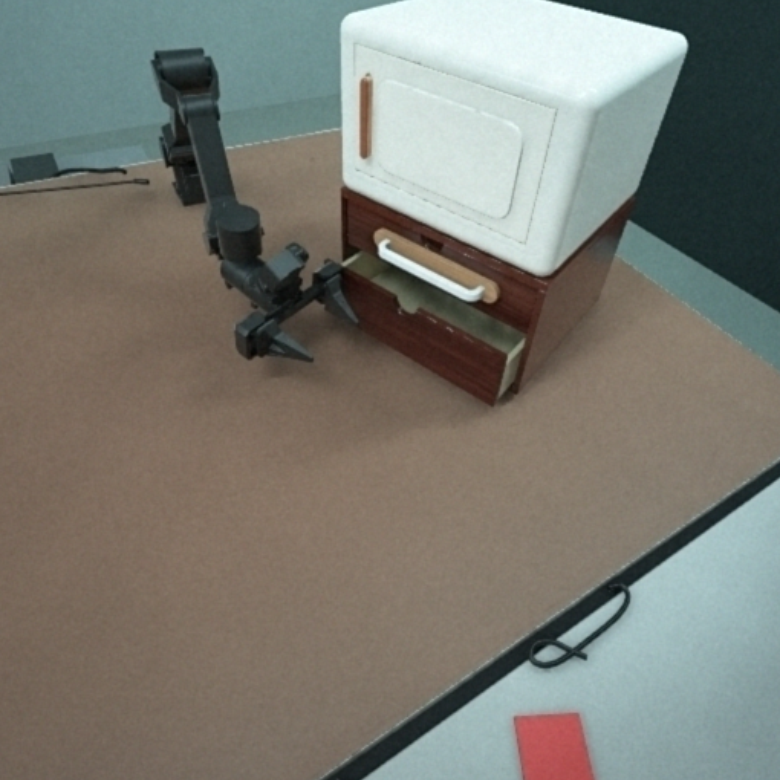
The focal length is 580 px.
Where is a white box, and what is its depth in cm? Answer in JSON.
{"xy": [496, 165], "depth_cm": 65.7}
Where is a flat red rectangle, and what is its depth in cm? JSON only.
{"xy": [560, 741], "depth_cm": 54.4}
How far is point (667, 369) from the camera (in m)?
0.92
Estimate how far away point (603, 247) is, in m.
0.87
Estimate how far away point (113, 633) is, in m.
0.57
